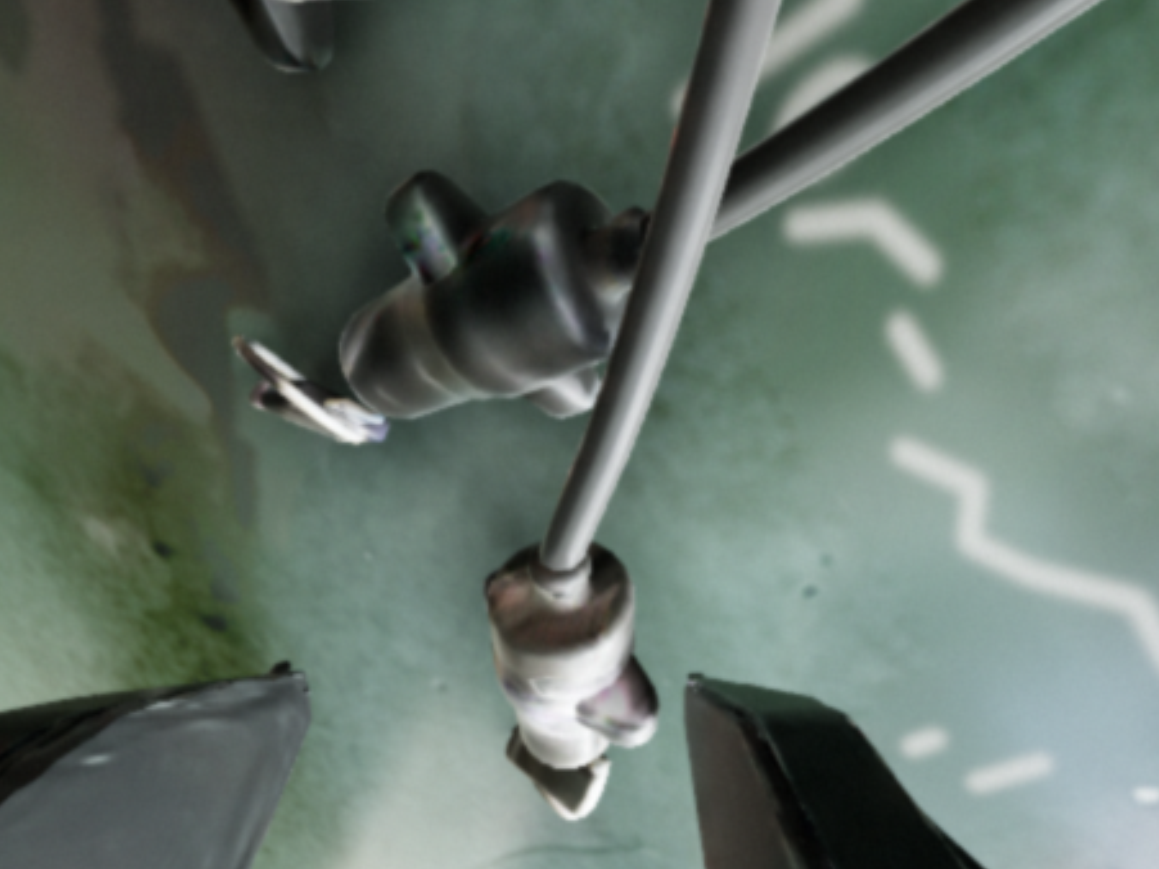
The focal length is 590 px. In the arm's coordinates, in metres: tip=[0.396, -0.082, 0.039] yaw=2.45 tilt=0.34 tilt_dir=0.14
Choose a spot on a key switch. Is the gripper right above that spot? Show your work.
Key switch: pixel (558, 692)
Where the gripper would land: (543, 599)
Gap right in the image ~ 0.003 m
Gap up in the image ~ -0.014 m
Image right, in the arm's axes = (cos(yaw), sin(yaw)) = (cos(2.45), sin(2.45)) = (-0.770, 0.638)
Image up, in the arm's axes = (-sin(yaw), cos(yaw)) = (-0.638, -0.770)
Move = gap right * image right + gap up * image up = 0.003 * (-0.770, 0.638) + (-0.014) * (-0.638, -0.770) = (0.007, 0.013) m
Goal = tip + move = (0.396, -0.082) + (0.007, 0.013) = (0.403, -0.069) m
Length of the move = sqrt(0.007**2 + 0.013**2) = 0.015 m
Lined up (within 0.02 m)? 0.015 < 0.02, so yes
